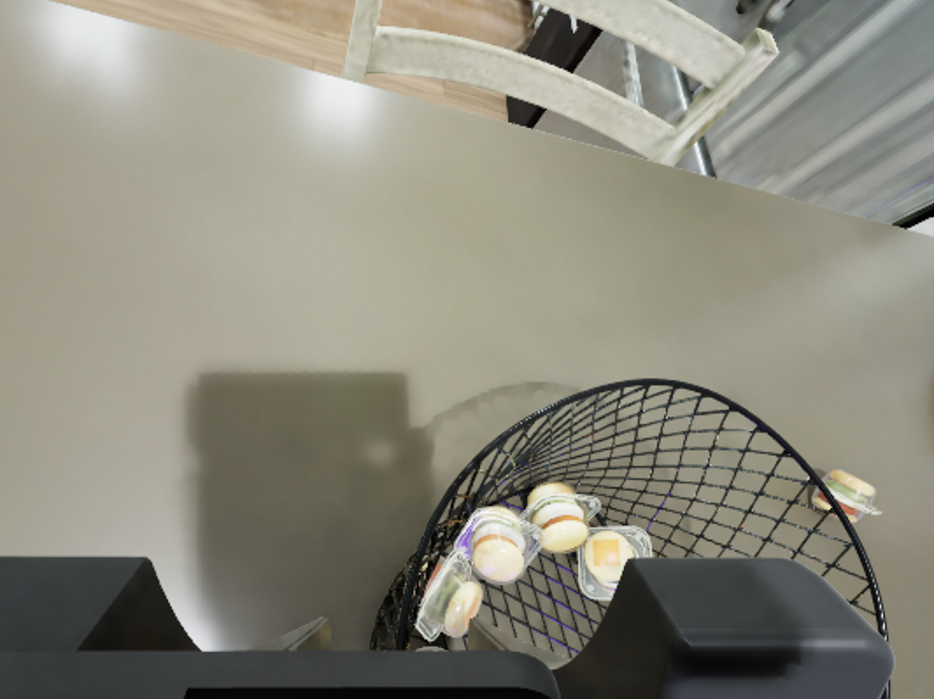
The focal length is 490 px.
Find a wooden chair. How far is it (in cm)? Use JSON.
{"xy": [728, 58], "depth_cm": 51.4}
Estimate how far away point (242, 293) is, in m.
0.259
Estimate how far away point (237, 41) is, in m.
1.507
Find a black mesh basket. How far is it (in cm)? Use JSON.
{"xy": [430, 535], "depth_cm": 14.1}
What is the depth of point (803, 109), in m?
0.736
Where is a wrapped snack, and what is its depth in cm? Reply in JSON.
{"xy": [496, 533], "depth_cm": 22.2}
